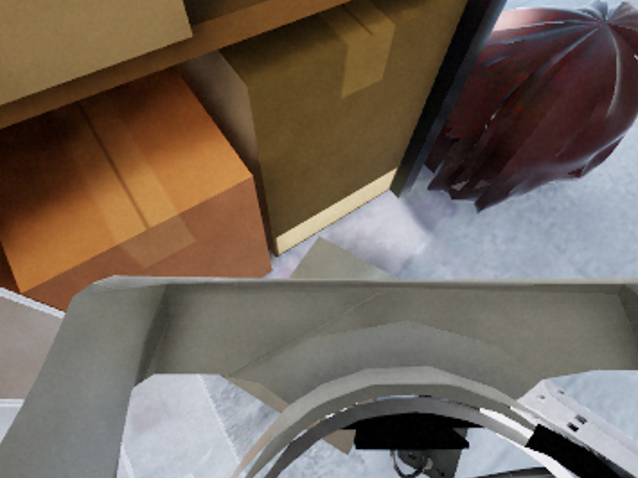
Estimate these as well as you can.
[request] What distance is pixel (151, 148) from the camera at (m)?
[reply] 0.326 m
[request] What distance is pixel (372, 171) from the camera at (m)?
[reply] 0.508 m
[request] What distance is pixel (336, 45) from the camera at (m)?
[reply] 0.276 m
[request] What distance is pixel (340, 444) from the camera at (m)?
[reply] 0.424 m
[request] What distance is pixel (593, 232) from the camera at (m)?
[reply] 0.597 m
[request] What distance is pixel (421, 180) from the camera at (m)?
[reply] 0.625 m
